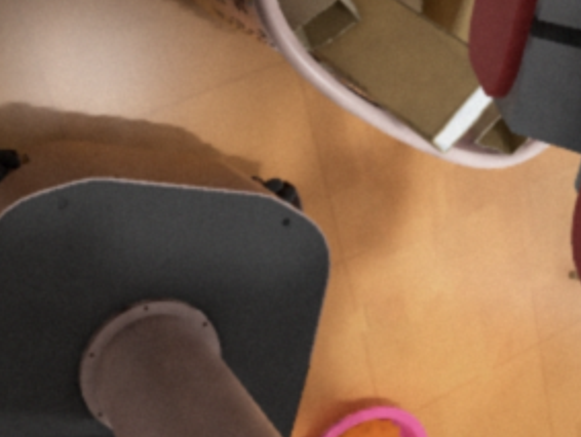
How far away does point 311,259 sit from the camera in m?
1.082

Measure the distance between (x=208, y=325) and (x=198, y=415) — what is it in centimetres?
24.2

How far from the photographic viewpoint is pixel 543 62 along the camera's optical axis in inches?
4.63

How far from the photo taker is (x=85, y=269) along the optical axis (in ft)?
3.056

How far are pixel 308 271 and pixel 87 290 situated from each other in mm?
313

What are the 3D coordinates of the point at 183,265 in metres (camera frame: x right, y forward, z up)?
(-0.139, 0.993, -0.061)

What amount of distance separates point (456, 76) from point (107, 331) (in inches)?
20.72

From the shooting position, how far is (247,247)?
1028 millimetres

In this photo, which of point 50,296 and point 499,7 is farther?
point 50,296

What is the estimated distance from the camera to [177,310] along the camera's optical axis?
0.997 meters

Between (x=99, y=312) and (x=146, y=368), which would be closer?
(x=146, y=368)

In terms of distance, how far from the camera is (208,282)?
3.340 feet

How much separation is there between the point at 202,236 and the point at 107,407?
23.9 centimetres

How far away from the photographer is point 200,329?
1.022 meters

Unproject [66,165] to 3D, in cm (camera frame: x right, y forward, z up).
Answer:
(-28.4, 94.7, 6.7)

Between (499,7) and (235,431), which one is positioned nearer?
(499,7)

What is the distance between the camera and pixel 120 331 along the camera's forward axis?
964mm
